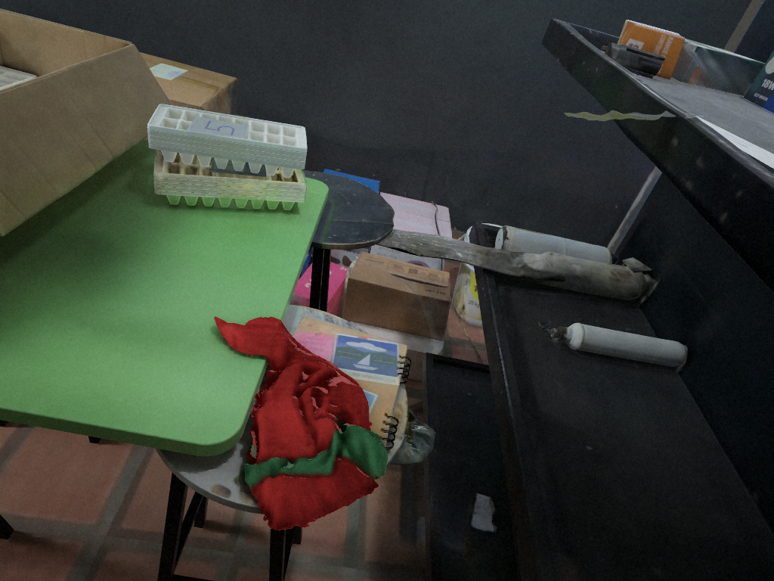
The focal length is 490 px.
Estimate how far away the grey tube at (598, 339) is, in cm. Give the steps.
True size: about 26.0 cm
Endpoints: (542, 330), (686, 355)
Size in pixels = sqrt((686 - 542)^2 + (355 - 330)^2) = 146 px
Depth = focal length * true size / size in pixels = 490 * 26.0 / 146 = 87.3 cm
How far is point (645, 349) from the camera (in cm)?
84.5
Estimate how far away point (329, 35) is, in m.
1.97
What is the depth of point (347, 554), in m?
1.11
